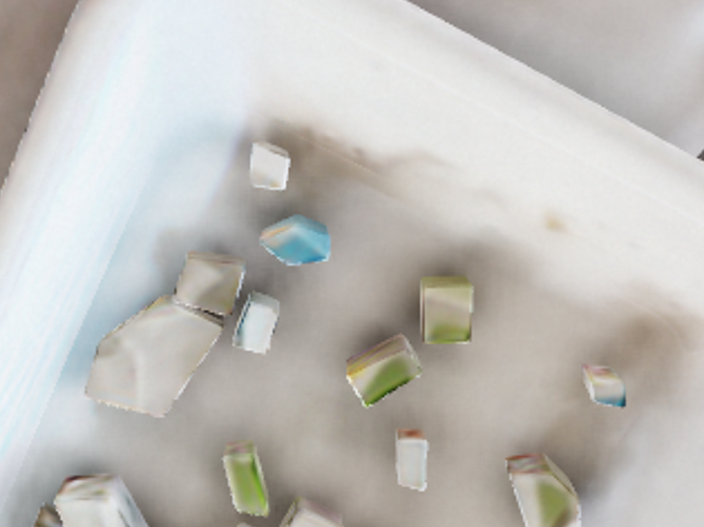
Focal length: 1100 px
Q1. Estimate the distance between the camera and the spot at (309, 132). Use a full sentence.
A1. The spot at (309, 132) lies at roughly 191 millimetres from the camera.

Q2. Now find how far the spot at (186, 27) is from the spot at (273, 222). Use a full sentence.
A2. Measured in 3D, the distance from the spot at (273, 222) to the spot at (186, 27) is 42 millimetres.

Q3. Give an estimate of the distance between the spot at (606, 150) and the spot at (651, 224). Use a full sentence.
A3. A straight line from the spot at (606, 150) to the spot at (651, 224) would be 18 millimetres long.

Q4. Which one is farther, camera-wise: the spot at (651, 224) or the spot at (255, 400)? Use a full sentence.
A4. Of the spot at (651, 224) and the spot at (255, 400), the one with the larger depth is the spot at (255, 400).

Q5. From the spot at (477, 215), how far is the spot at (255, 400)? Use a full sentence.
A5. The distance of the spot at (477, 215) from the spot at (255, 400) is about 56 millimetres.

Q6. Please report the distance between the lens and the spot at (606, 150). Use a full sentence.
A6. In this image, the depth of the spot at (606, 150) is roughly 173 millimetres.

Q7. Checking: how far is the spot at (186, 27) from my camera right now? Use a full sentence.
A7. The spot at (186, 27) lies at roughly 173 millimetres from the camera.

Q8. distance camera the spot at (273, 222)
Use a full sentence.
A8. The camera is separated from the spot at (273, 222) by 200 millimetres.

